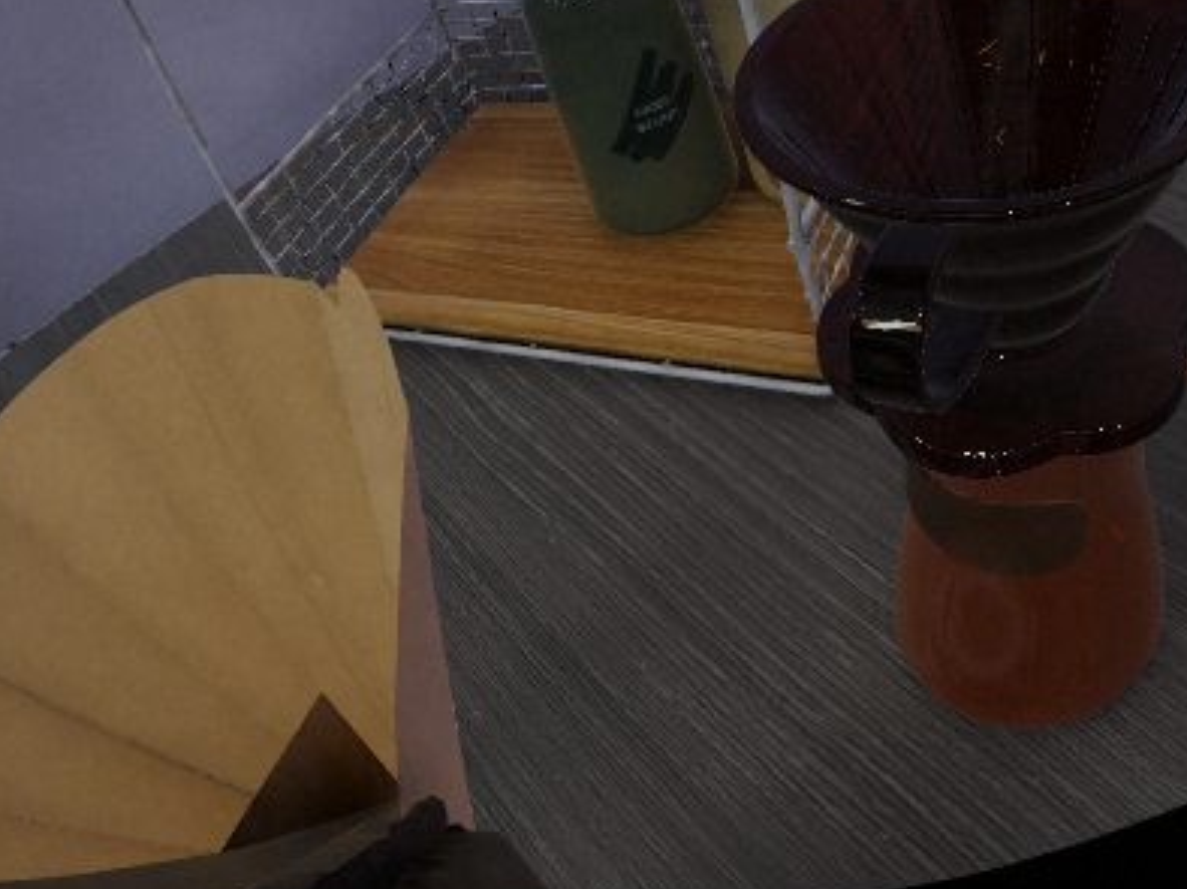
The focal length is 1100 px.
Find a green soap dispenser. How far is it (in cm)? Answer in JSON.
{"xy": [631, 46], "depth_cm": 45.2}
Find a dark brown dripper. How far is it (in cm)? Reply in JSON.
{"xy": [1001, 179], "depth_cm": 25.3}
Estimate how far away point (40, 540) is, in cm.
15.7
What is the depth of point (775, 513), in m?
0.401
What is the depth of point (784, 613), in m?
0.369
